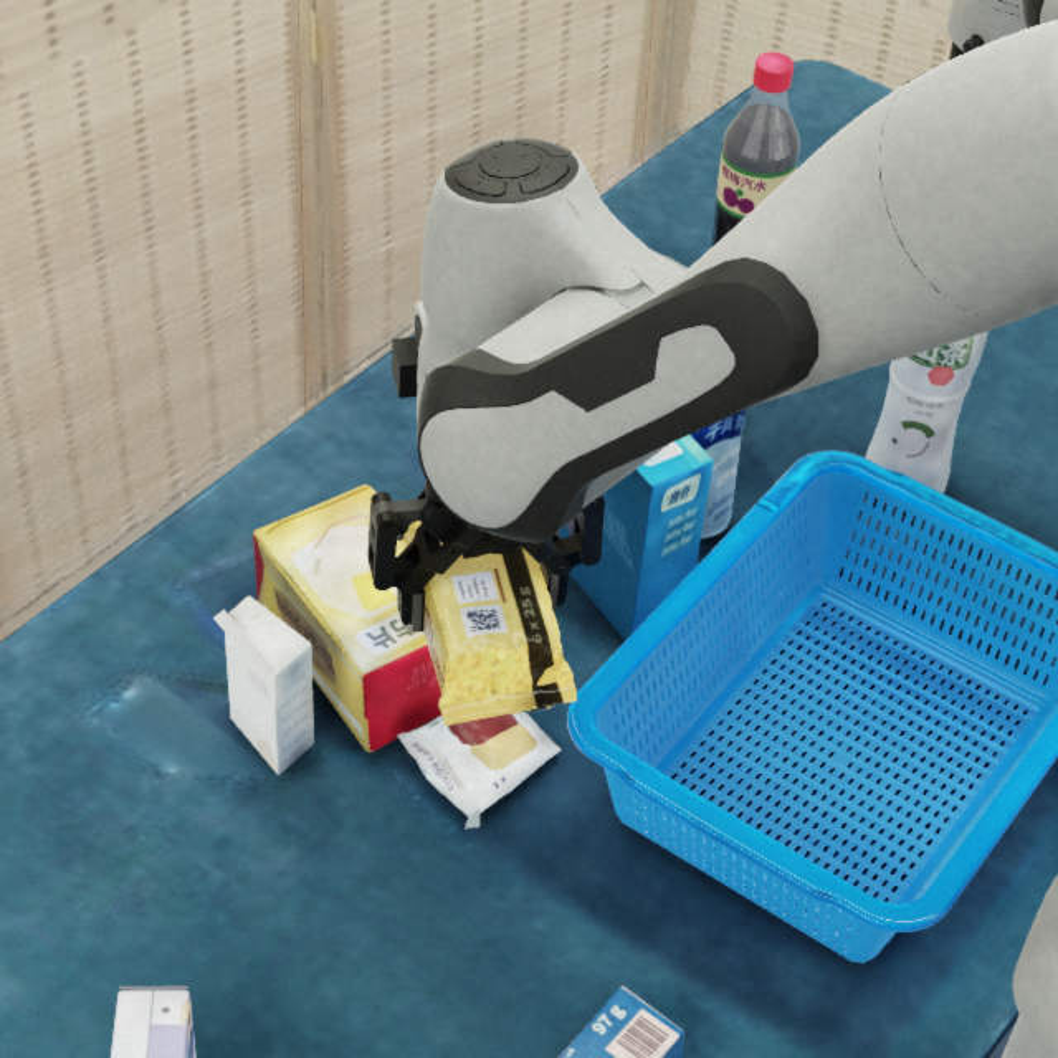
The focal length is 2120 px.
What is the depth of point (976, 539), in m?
1.495
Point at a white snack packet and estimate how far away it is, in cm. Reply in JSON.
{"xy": [473, 751], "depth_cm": 142.6}
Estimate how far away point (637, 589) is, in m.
1.494
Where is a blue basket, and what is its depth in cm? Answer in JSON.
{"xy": [791, 552], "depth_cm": 153.2}
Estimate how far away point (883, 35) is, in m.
2.341
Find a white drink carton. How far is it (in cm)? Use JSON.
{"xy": [275, 680], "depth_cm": 136.4}
